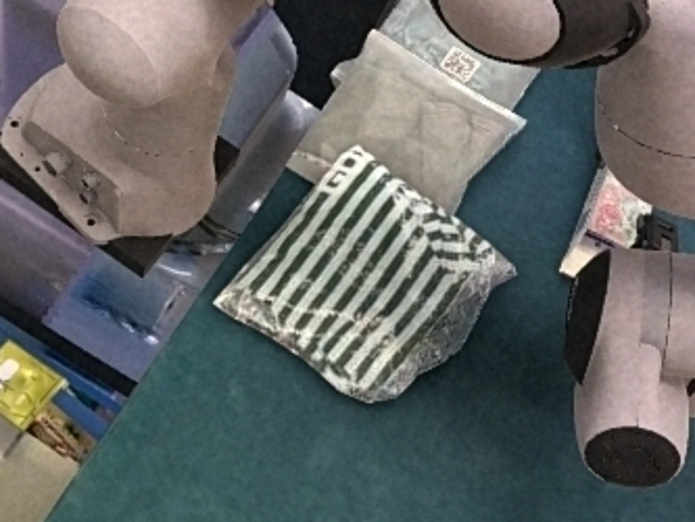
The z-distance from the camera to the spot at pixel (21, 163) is 111cm.
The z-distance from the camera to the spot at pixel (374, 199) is 118cm.
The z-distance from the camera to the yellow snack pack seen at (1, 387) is 156cm.
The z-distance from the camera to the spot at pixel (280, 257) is 114cm.
